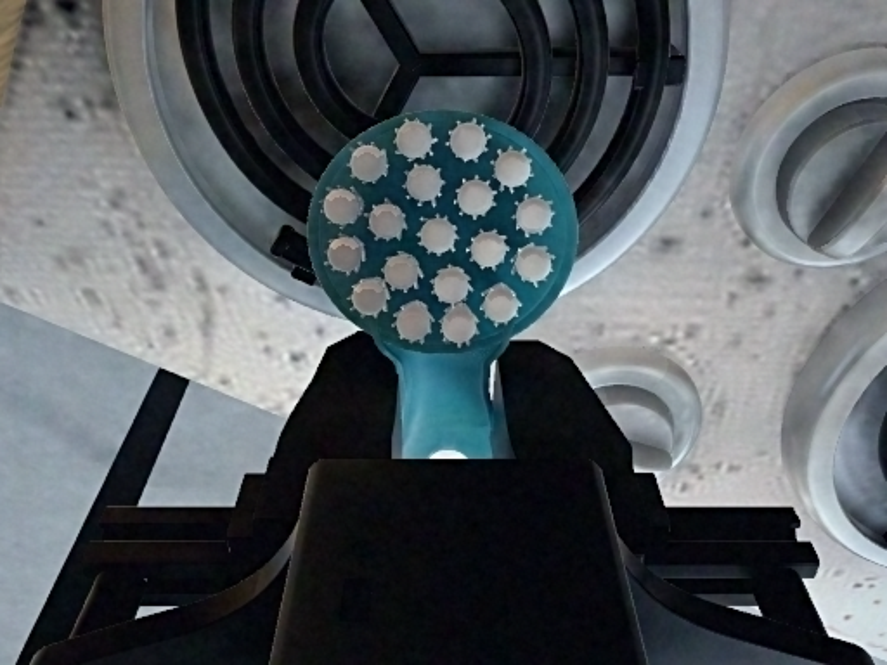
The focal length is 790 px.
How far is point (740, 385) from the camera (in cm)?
23.1
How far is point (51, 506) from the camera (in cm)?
111.9
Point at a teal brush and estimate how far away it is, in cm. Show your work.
Pixel: (383, 243)
Edge pixels: (307, 227), (531, 324)
Span in the image = √((531 - 307)² + (324 - 227)²) = 244 px
Physical span ≈ 3.7 cm
Distance = focal length · physical span / span in the image = 790 · 3.7 / 244 = 12.0 cm
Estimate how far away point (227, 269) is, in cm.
20.8
